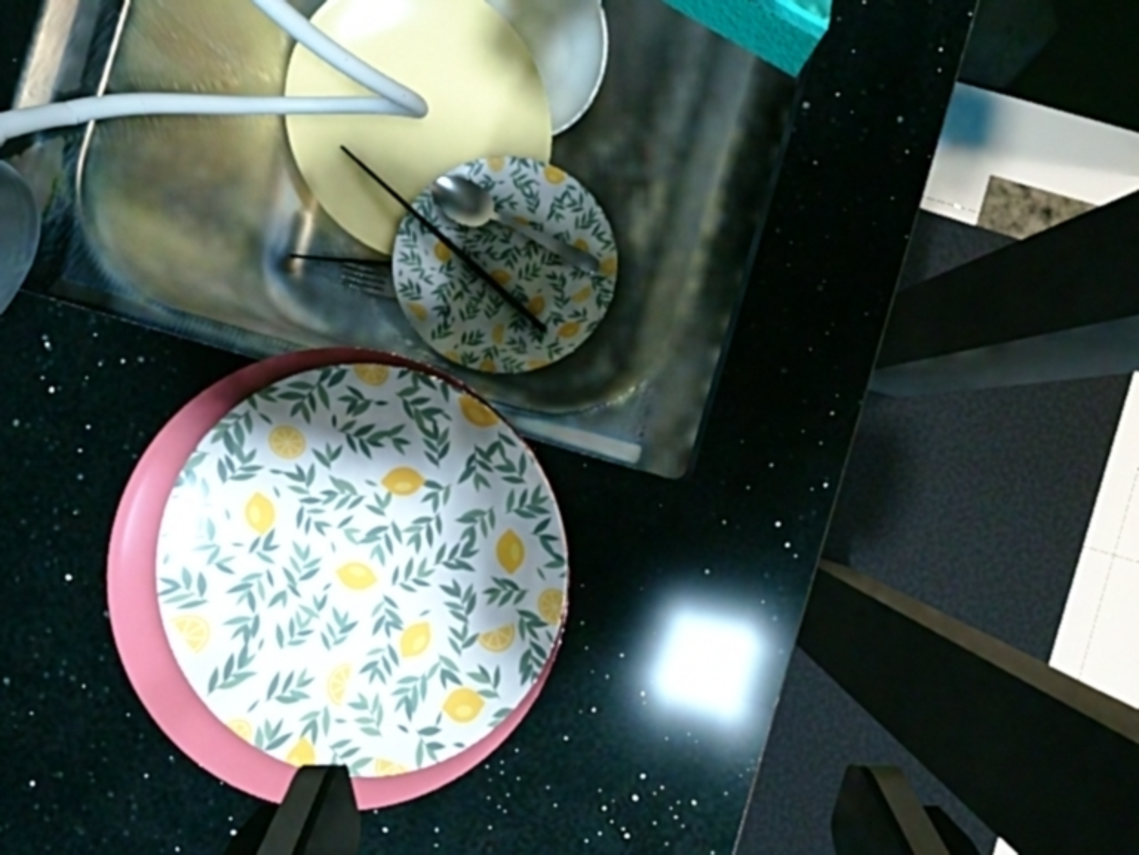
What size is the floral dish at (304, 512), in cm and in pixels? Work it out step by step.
True span ≈ 19.9 cm
Edge pixels: (361, 364), (361, 776)
Span in pixels = 776 - 364 = 412 px
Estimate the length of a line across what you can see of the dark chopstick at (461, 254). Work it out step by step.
True span ≈ 24.0 cm
Edge pixels: (340, 145), (544, 330)
Span in pixels = √((544 - 340)² + (330 - 145)²) = 275 px
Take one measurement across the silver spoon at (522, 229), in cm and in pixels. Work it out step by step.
True span ≈ 17.1 cm
Edge pixels: (431, 184), (598, 268)
Span in pixels = √((598 - 431)² + (268 - 184)²) = 187 px
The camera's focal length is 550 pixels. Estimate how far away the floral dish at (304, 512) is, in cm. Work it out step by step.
Distance = focal length × true span / span in pixels = 550 × 19.9 / 412 = 26.6 cm
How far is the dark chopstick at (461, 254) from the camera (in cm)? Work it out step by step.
Distance = focal length × true span / span in pixels = 550 × 24.0 / 275 = 48.0 cm
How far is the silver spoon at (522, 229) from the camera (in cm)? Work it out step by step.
Distance = focal length × true span / span in pixels = 550 × 17.1 / 187 = 50.3 cm
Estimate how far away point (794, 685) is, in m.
1.130
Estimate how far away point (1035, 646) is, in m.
1.127
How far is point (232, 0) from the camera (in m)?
0.395
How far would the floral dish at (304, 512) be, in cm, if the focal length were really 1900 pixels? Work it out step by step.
Distance = focal length × true span / span in pixels = 1900 × 19.9 / 412 = 91.8 cm
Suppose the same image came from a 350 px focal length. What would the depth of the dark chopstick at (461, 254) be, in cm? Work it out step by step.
Distance = focal length × true span / span in pixels = 350 × 24.0 / 275 = 30.5 cm
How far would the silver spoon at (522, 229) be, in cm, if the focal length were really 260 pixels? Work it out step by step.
Distance = focal length × true span / span in pixels = 260 × 17.1 / 187 = 23.8 cm
